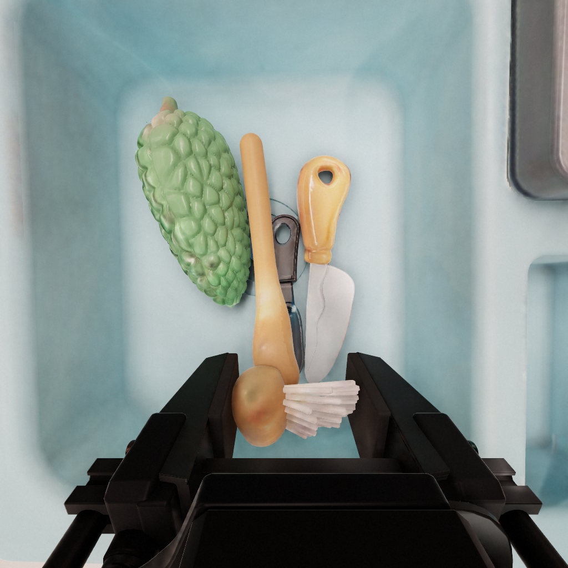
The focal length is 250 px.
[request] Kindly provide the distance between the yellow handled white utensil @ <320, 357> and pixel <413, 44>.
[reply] approx. 0.161 metres
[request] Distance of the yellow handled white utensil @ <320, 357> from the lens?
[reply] approx. 0.148 metres
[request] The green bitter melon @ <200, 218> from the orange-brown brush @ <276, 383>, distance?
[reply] approx. 0.075 metres
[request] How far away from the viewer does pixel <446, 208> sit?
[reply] approx. 0.105 metres
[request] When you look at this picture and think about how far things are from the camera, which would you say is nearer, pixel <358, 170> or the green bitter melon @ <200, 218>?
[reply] the green bitter melon @ <200, 218>
